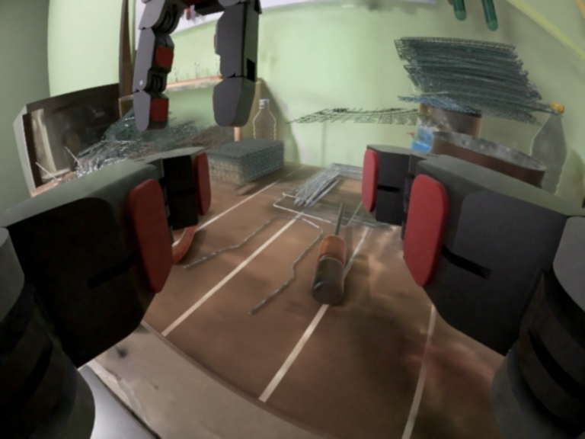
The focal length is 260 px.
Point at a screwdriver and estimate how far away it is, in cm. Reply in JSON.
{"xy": [334, 285], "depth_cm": 20.1}
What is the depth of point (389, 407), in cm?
12.9
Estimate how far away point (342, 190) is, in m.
0.434
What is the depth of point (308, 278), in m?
0.244
